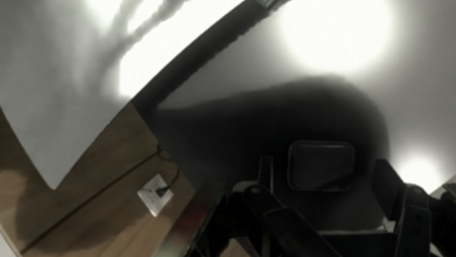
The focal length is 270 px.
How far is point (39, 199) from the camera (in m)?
0.369
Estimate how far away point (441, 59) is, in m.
0.149
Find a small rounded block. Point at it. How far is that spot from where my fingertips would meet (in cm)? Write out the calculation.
Where the fingertips would meet: pixel (323, 166), depth ≈ 16.9 cm
Small rounded block: pixel (310, 164), depth ≈ 16.6 cm
Ahead = object depth - fingertip depth = 16.6 - 16.9 = -0.3 cm
Right of the fingertips ≈ -0.9 cm
Down from the fingertips ≈ -0.1 cm
Straight-line distance = √(ahead² + right² + down²) = √((-0.3)² + (-0.9)² + (-0.1)²) = 1.0 cm
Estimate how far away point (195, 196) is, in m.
0.108
